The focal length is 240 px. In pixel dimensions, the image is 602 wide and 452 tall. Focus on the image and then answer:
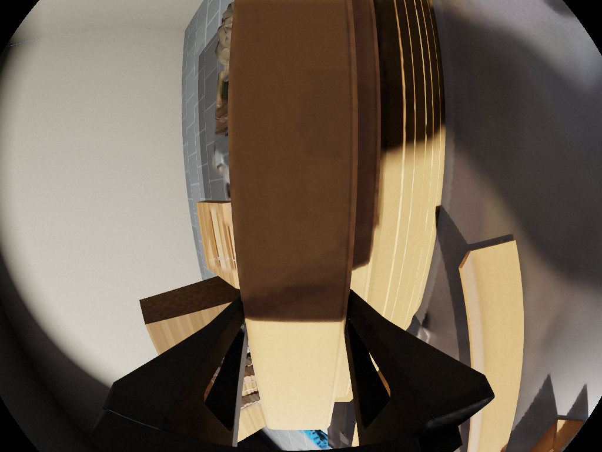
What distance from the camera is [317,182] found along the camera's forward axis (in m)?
0.082

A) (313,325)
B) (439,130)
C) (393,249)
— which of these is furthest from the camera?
(439,130)

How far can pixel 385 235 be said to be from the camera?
0.398 ft

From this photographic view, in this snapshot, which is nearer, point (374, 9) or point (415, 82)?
point (374, 9)

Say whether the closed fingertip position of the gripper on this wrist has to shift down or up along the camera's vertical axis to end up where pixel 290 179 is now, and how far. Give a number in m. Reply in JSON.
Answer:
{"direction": "up", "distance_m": 0.052}

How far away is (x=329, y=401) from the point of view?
118 mm

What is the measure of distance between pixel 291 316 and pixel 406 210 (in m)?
0.091

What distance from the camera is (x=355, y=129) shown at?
7.8 centimetres

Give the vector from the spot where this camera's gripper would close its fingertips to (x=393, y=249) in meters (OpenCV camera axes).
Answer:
(0.057, -0.022, 0.022)

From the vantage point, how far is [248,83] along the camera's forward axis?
0.072m

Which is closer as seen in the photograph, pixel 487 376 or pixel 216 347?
pixel 216 347

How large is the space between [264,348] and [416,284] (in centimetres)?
14.6

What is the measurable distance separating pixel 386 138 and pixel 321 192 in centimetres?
4.9

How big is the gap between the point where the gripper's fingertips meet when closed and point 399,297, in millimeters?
95

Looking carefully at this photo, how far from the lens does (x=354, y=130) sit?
0.255 ft

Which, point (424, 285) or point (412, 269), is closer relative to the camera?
point (412, 269)

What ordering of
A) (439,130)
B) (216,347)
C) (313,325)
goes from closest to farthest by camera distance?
(216,347) < (313,325) < (439,130)

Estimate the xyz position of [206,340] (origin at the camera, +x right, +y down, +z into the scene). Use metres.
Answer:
(-0.029, 0.035, 0.064)

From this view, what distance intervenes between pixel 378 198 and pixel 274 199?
0.056 m

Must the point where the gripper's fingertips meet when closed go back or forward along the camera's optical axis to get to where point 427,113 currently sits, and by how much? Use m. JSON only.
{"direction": "forward", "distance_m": 0.025}

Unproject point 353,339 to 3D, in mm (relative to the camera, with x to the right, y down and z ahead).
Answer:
(22, 49, 93)

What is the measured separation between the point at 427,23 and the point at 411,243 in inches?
7.07

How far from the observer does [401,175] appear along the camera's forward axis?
121 mm

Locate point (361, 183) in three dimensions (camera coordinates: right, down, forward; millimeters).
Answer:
(28, -20, 107)

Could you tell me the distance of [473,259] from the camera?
6.73 inches

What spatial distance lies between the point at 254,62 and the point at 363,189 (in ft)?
0.237

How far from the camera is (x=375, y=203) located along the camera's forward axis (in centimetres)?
11.0
